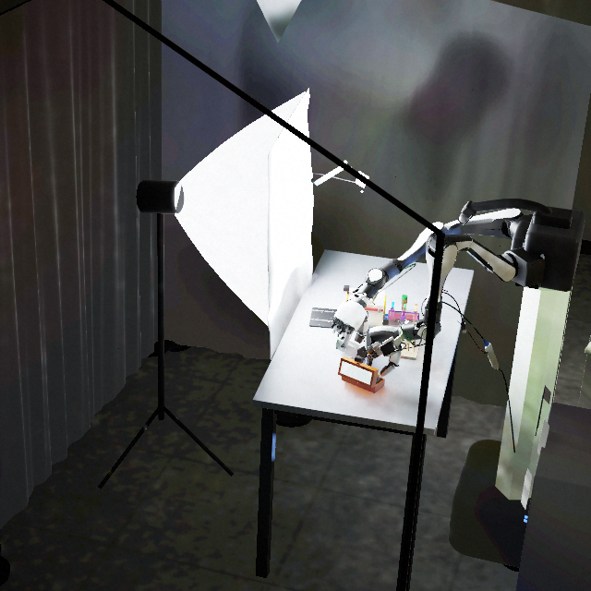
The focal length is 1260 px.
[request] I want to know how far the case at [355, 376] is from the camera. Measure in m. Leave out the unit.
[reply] 4.10
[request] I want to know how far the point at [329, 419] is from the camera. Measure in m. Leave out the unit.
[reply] 4.07
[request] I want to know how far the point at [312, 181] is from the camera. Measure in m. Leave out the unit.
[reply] 4.64
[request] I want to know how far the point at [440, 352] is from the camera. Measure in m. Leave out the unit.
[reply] 4.37
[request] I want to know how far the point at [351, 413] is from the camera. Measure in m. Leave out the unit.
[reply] 4.00
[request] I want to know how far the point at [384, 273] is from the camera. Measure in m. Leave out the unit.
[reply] 4.32
